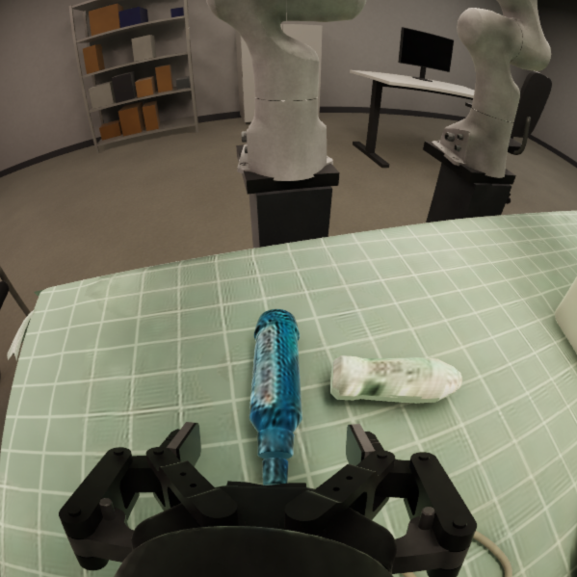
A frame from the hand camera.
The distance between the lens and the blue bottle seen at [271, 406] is 8.6 inches.
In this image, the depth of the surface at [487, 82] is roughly 19.4 inches.
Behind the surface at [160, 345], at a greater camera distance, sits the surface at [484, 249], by 5.0 inches.
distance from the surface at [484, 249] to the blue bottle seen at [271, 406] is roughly 16.3 inches
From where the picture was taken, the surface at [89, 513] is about 2.8 inches away.
